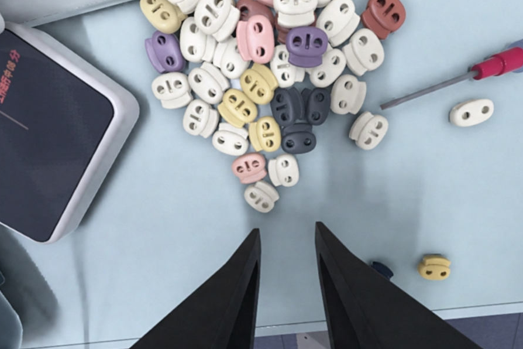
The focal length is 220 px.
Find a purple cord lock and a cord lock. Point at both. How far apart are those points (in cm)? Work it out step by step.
Purple cord lock: at (171, 48), depth ~ 10.8 cm
Cord lock: at (249, 172), depth ~ 12.7 cm
Gap in the image plane ~ 7.0 cm
Depth gap = 12.7 - 10.8 = 1.9 cm
Total distance = sqrt(gap in the image plane**2 + depth gap**2) = sqrt(7.0**2 + 1.9**2) = 7.3 cm
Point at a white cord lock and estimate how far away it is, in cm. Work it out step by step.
Pixel: (202, 118)
Opposite edges: (185, 111), (216, 126)
Size in the image = sqrt((216 - 185)**2 + (126 - 111)**2) = 34 px
Real size ~ 1.7 cm
Distance from the camera = focal length * real size / size in the image = 220 * 1.7 / 34 = 11.0 cm
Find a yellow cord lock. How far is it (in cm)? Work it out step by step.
Pixel: (268, 86)
Opposite edges: (245, 70), (272, 97)
Size in the image = sqrt((272 - 245)**2 + (97 - 70)**2) = 38 px
Real size ~ 1.9 cm
Distance from the camera = focal length * real size / size in the image = 220 * 1.9 / 38 = 11.0 cm
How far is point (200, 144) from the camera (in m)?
0.13
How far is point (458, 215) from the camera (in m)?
0.14
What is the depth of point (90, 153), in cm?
11.1
